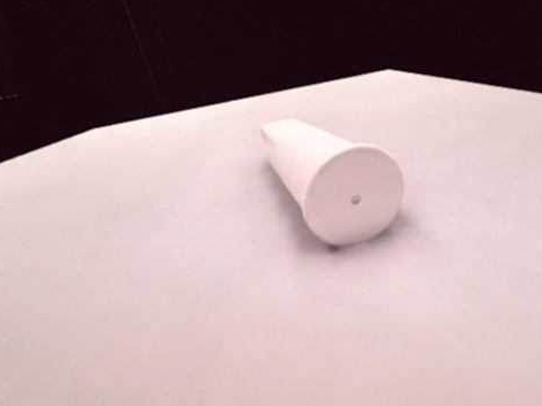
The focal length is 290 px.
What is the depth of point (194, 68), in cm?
101.1
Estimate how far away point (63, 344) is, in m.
0.063
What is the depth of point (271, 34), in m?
1.032
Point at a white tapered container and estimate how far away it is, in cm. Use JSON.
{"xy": [346, 186], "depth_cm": 6.6}
